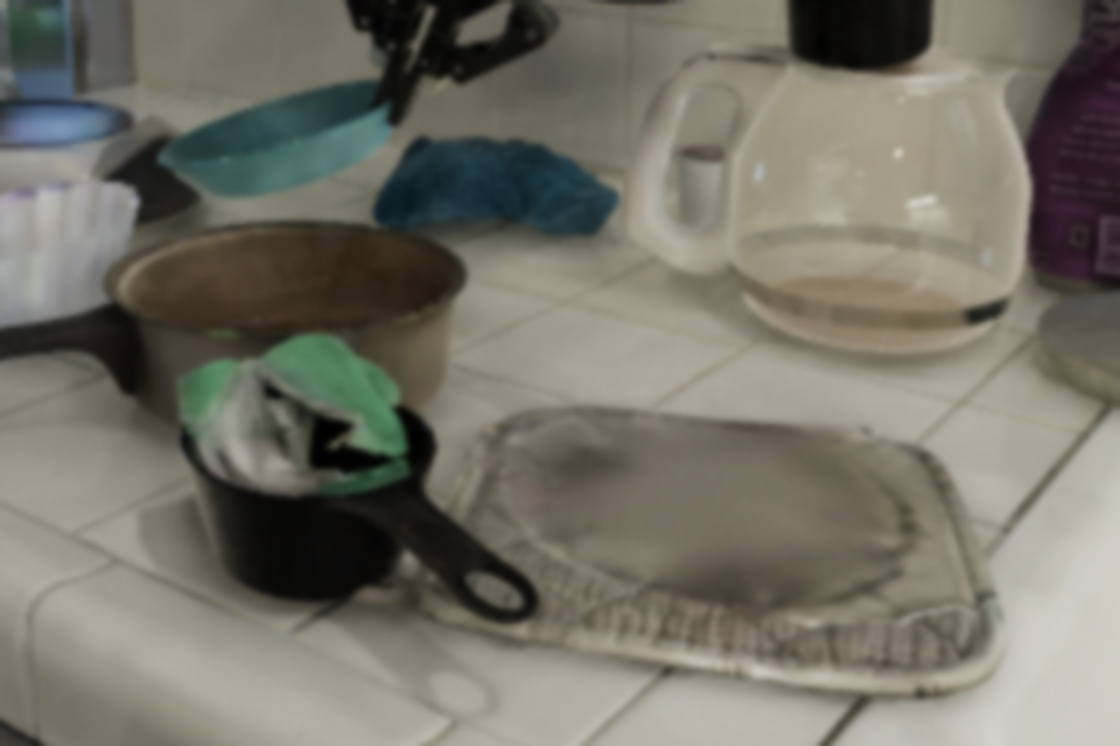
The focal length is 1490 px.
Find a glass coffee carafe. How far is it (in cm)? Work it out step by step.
Location: (904, 162)
Edges: (623, 194), (1028, 201)
Size in the image = sqrt((1028 - 623)**2 + (201 - 194)**2) = 405 px
Physical size ~ 20.6 cm
Depth = focal length * physical size / size in the image = 1490 * 20.6 / 405 = 75.8 cm
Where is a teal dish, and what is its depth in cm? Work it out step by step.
Location: (267, 155)
Edges: (182, 178), (388, 109)
Size in the image = sqrt((388 - 182)**2 + (178 - 109)**2) = 217 px
Physical size ~ 11.6 cm
Depth = focal length * physical size / size in the image = 1490 * 11.6 / 217 = 79.6 cm
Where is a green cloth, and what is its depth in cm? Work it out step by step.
Location: (215, 411)
Edges: (178, 423), (395, 410)
Size in the image = sqrt((395 - 178)**2 + (423 - 410)**2) = 217 px
Physical size ~ 8.0 cm
Depth = focal length * physical size / size in the image = 1490 * 8.0 / 217 = 54.9 cm
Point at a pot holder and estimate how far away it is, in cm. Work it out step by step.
Location: (792, 537)
Edges: (448, 497), (993, 581)
Size in the image = sqrt((993 - 448)**2 + (581 - 497)**2) = 551 px
Physical size ~ 20.2 cm
Depth = focal length * physical size / size in the image = 1490 * 20.2 / 551 = 54.6 cm
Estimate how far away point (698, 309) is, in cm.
81.2
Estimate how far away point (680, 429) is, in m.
0.640
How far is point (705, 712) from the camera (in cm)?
46.0
